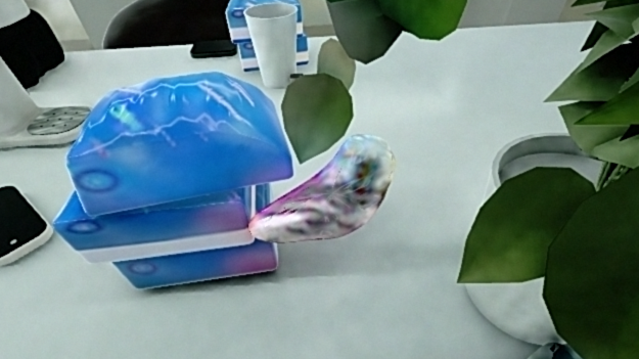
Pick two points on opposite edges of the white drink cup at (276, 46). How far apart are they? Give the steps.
True size ≈ 7.2 cm
Endpoints: (253, 46), (296, 46)
Apparent size = 296 − 253 = 43 px
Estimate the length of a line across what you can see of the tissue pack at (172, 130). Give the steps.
True size ≈ 8.6 cm
Endpoints: (162, 77), (185, 198)
Apparent size = √((185 − 162)² + (198 − 77)²) = 123 px
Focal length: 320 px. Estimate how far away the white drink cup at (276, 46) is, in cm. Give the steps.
Depth = focal length × true size / apparent size = 320 × 7.2 / 43 = 53.6 cm
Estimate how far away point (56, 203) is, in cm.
39.2
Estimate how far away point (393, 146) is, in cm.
45.3
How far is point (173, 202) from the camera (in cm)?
23.2
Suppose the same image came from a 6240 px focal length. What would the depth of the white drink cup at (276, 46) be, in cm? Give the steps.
Depth = focal length × true size / apparent size = 6240 × 7.2 / 43 = 1044.8 cm
